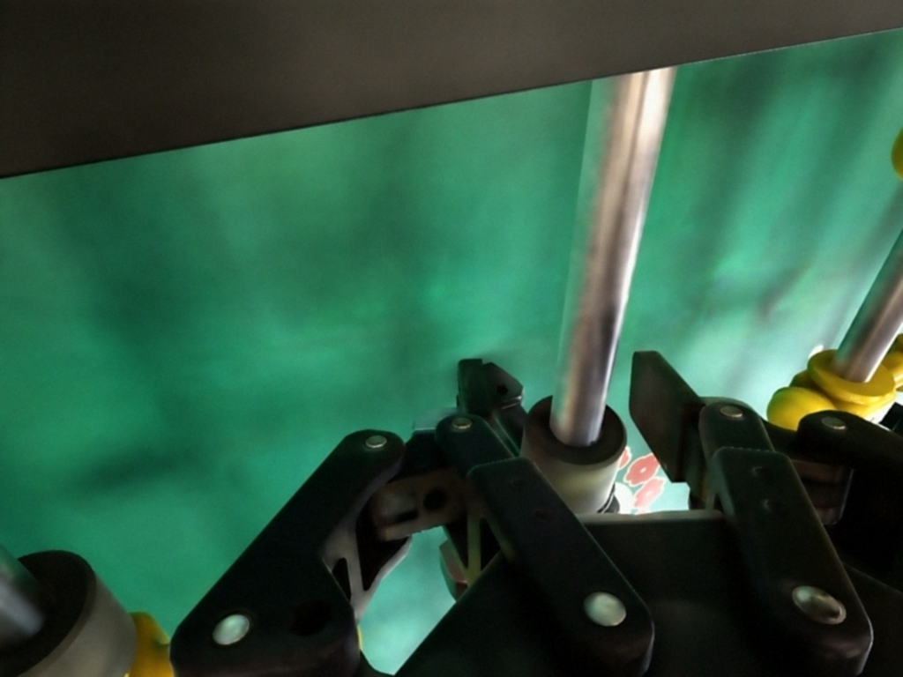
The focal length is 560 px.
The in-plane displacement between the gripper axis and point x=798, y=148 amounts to 13.3 cm right and 6.2 cm up.
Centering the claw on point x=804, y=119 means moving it 13.0 cm right and 7.4 cm up.
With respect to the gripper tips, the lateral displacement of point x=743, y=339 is 15.1 cm right.
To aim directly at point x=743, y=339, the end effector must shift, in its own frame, down.
